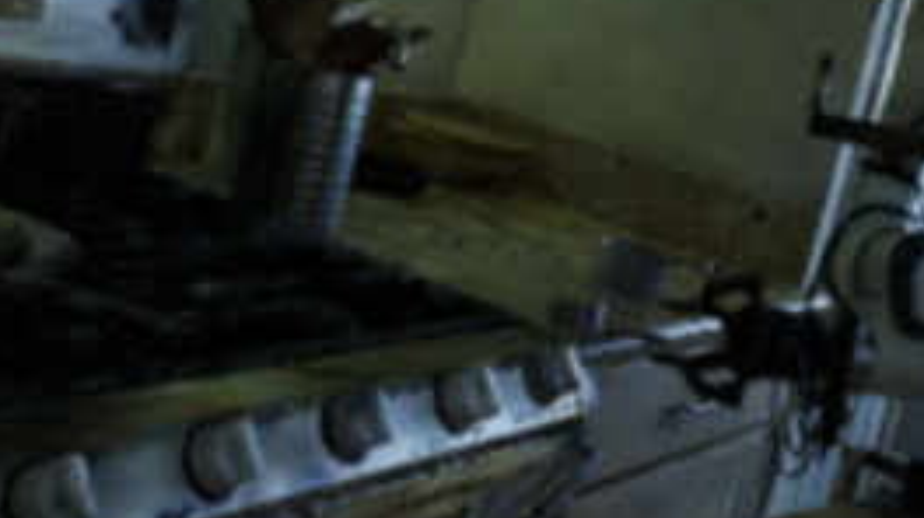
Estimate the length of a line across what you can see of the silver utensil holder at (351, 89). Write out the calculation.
Real size ≈ 11.8 cm
Edge pixels: (245, 128), (356, 156)
Apparent size = √((356 − 245)² + (156 − 128)²) = 114 px
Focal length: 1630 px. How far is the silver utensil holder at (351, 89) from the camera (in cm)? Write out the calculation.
Depth = focal length × real size ÷ apparent size = 1630 × 11.8 ÷ 114 = 168.7 cm
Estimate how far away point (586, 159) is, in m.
2.355
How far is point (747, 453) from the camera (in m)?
2.111
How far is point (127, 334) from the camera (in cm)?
113.8
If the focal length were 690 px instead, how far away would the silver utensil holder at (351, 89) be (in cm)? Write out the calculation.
Depth = focal length × real size ÷ apparent size = 690 × 11.8 ÷ 114 = 71.4 cm
